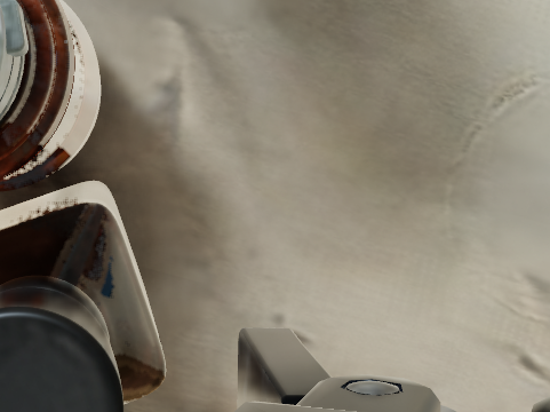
In the end effector's own frame, reaching the spot at pixel <217, 175> takes a move of 38 millimeters to the right, 24 millimeters up and 144 millimeters forward.
